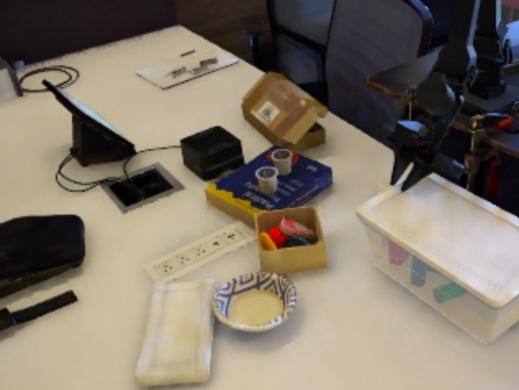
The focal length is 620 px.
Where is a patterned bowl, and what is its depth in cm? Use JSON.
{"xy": [251, 308], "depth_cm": 115.7}
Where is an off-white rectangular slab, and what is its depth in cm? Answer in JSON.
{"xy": [459, 226], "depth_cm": 112.7}
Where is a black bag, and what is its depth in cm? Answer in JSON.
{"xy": [4, 249], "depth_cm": 125.0}
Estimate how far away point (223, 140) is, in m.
1.552
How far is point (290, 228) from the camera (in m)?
1.264
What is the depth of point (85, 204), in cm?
147.7
